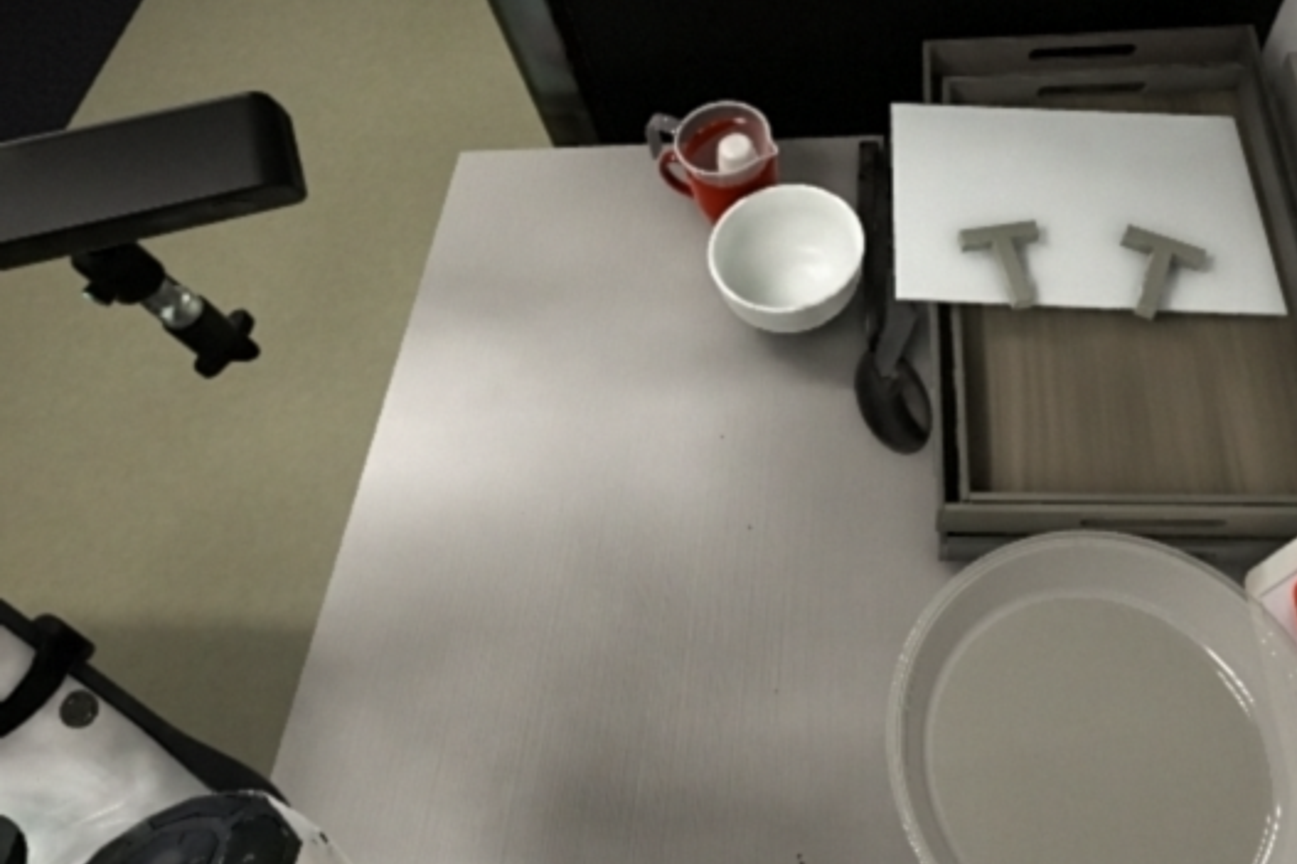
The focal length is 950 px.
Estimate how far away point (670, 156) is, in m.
0.85
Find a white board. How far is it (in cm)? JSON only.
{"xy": [1165, 180], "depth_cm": 78.9}
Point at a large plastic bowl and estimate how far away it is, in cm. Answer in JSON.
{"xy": [1084, 848], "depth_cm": 58.8}
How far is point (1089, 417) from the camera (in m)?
0.70
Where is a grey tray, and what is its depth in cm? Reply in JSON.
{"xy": [1180, 518], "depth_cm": 63.1}
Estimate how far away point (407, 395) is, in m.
0.84
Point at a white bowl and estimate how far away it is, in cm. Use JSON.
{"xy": [808, 276], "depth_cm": 84.6}
